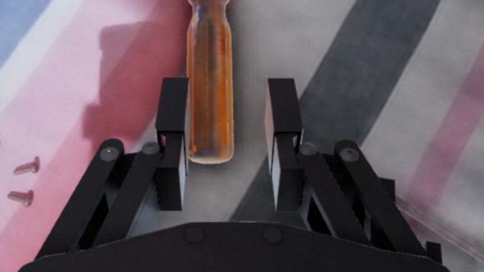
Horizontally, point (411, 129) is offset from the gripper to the right.
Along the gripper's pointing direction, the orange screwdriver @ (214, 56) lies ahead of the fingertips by one inch.
